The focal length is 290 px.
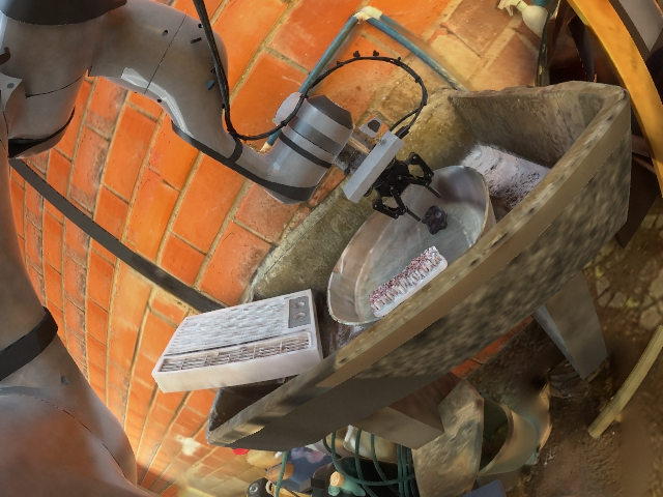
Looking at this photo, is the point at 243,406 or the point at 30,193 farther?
the point at 30,193

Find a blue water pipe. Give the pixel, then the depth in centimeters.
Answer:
(398, 36), 60.4 centimeters

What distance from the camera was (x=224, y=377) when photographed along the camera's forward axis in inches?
23.37

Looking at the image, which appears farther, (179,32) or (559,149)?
(559,149)

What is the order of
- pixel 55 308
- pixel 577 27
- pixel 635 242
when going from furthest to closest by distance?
pixel 55 308, pixel 635 242, pixel 577 27

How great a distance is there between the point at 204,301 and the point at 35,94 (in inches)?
39.22

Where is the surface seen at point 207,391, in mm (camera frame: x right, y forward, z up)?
(-637, 1298, -738)

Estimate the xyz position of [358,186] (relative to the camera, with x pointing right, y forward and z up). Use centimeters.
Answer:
(4.5, 46.9, 10.0)

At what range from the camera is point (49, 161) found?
782 mm

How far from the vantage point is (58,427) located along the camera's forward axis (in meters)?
0.069

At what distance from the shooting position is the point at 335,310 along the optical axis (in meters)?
0.556

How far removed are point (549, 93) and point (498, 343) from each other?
43.32 inches

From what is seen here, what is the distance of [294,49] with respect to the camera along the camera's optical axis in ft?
2.131

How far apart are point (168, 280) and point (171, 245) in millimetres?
159

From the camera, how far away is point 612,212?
0.819 ft

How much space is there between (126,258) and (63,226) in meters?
0.406

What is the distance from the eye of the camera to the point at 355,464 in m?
0.931

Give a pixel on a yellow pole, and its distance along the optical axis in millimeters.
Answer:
(629, 390), 469 millimeters

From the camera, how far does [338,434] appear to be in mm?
1076
